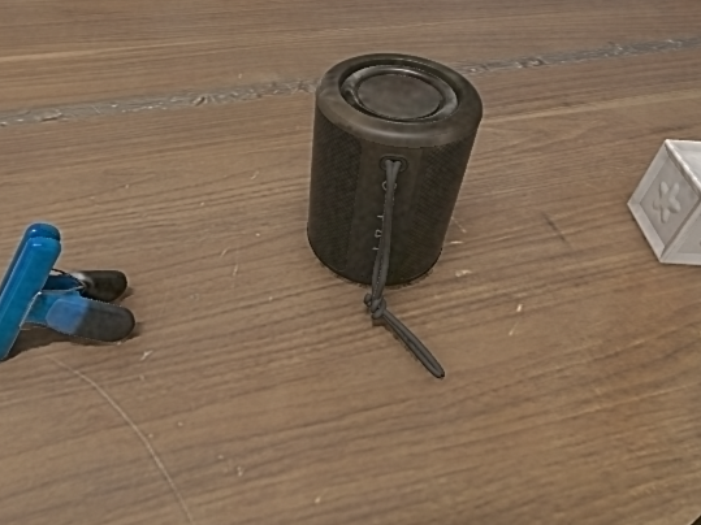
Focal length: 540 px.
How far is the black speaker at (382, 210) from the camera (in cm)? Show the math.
Real size ≈ 7.3 cm
Endpoints: (309, 199), (449, 220)
Size in pixels = √((449 − 309)² + (220 − 199)²) = 142 px
Distance from the camera = focal length × real size ÷ size in pixels = 540 × 7.3 ÷ 142 = 27.8 cm
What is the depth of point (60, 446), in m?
0.231
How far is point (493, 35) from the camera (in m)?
0.538
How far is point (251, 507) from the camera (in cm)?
21.6
